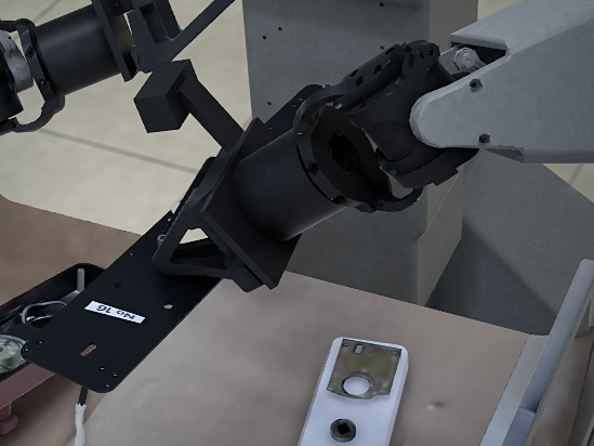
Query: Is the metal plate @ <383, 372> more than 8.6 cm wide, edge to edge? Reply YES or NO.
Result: NO.
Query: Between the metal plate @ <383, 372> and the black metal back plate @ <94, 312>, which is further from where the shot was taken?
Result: metal plate
